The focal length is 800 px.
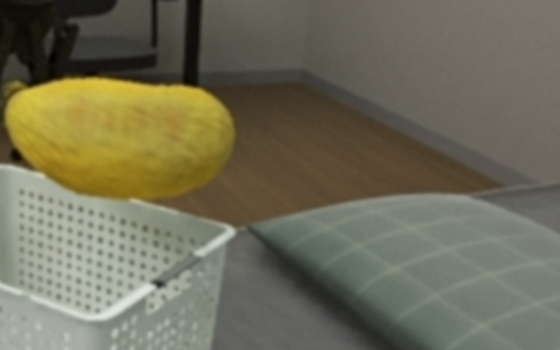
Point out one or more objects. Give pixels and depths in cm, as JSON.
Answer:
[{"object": "yellow plush toy", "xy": [56, 134], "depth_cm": 72.1}]

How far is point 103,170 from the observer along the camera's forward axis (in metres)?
0.721

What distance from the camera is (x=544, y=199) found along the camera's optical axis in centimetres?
167.1

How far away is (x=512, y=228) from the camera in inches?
48.44

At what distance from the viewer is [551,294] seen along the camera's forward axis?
1023mm

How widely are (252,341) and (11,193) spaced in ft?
1.197

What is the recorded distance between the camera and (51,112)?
0.725 m

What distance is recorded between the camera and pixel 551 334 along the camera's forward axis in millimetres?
945

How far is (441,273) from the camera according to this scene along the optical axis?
1075 mm

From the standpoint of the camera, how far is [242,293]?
1170 mm

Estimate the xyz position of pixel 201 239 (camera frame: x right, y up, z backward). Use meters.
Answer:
(-0.088, -0.071, -0.879)

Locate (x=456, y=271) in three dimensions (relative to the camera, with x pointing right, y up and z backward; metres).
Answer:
(0.225, -0.127, -1.077)
